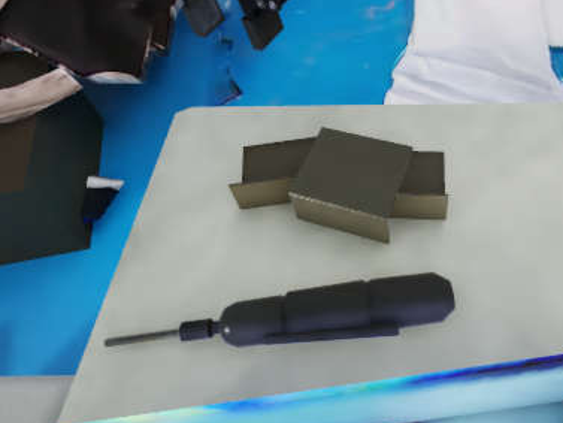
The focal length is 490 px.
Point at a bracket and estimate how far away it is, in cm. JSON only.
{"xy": [348, 168], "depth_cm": 38.4}
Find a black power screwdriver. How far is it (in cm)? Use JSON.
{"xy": [360, 311], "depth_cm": 32.2}
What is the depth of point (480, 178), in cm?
41.3
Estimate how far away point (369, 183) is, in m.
0.37
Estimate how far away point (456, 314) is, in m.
0.35
